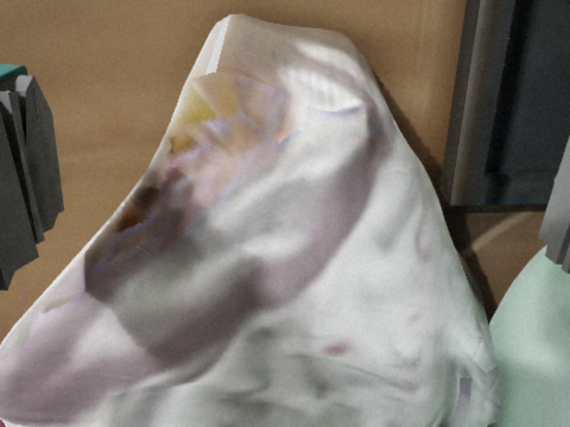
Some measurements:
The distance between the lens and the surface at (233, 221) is 9.7cm.
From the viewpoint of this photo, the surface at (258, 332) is 10.8cm away.
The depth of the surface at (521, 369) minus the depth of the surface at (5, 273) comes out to 6.2cm.
